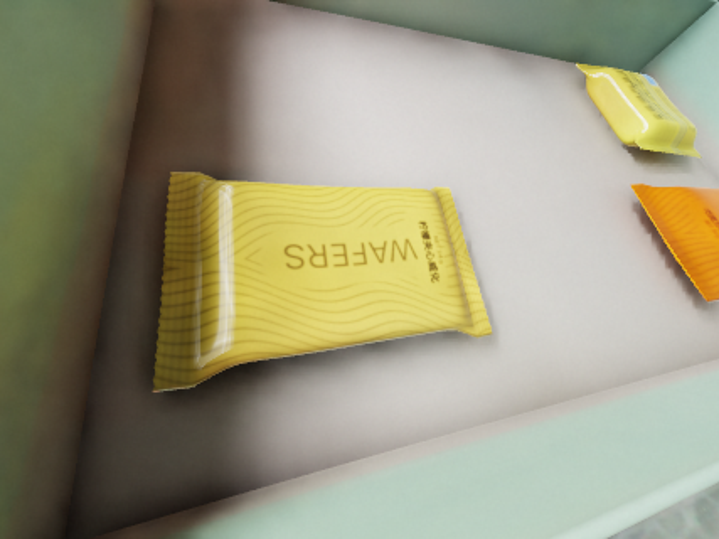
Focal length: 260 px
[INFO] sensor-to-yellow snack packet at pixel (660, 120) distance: 6.2 inches
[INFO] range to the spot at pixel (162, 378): 2.5 inches
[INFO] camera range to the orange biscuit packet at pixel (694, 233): 5.1 inches
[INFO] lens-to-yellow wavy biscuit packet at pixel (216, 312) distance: 2.7 inches
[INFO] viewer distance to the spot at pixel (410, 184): 4.6 inches
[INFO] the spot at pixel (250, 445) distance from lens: 2.8 inches
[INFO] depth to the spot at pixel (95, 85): 3.1 inches
